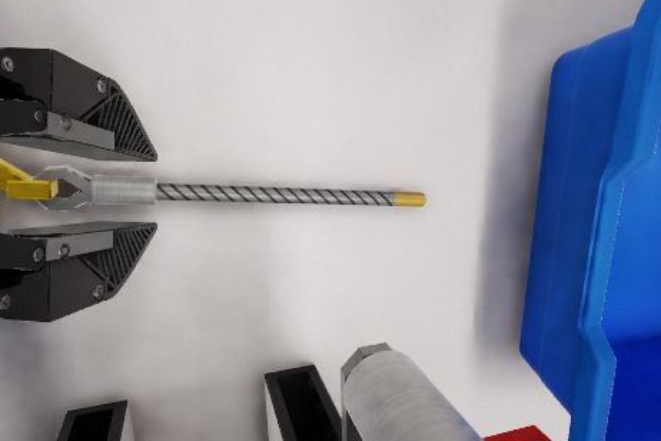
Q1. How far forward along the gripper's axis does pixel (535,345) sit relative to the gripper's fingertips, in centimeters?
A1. About 8.8cm along the axis.

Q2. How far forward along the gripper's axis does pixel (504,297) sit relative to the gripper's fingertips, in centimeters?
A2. About 9.9cm along the axis.

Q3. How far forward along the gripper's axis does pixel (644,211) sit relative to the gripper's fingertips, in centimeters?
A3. About 11.6cm along the axis.

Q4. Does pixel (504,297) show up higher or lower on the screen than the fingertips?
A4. In the 2D image, pixel (504,297) appears lower than the fingertips.

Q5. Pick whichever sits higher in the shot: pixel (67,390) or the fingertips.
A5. In the shot, the fingertips appear higher than pixel (67,390).

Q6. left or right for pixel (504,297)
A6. Confirmed: right.

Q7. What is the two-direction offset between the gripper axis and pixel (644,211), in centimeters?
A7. It's 29.1cm right and 1.0cm down in the gripper's frame.

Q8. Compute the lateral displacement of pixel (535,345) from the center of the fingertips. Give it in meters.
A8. 0.212m right, approximately.

